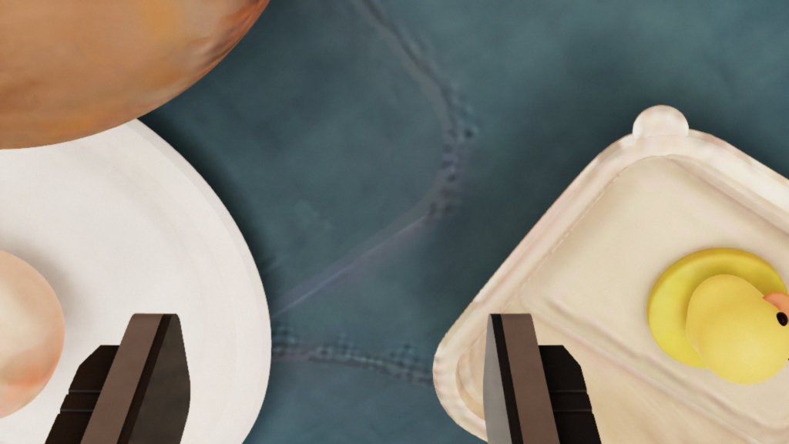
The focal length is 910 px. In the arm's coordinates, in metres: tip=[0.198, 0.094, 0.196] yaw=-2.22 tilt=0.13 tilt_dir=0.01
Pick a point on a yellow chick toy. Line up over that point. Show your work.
Yellow chick toy: pixel (744, 332)
Where the gripper would land: (403, 64)
Error right in the picture ≈ 0.113 m
Error up in the picture ≈ -0.073 m
Picture right, in the arm's axes = (cos(yaw), sin(yaw)) = (cos(-2.22), sin(-2.22)) = (-0.605, -0.797)
Picture up, in the arm's axes = (-sin(yaw), cos(yaw)) = (0.797, -0.605)
Move = error right × picture right + error up × picture up = 0.113 × (-0.605, -0.797) + (-0.073) × (0.797, -0.605) = (-0.127, -0.046) m
Target = tip + move = (0.198, 0.094) + (-0.127, -0.046) = (0.071, 0.048) m
Distance to move = √((-0.127)² + (-0.046)²) = 0.135 m
Lined up before the move (within 0.02 m)? 0.135 ≥ 0.02, so no
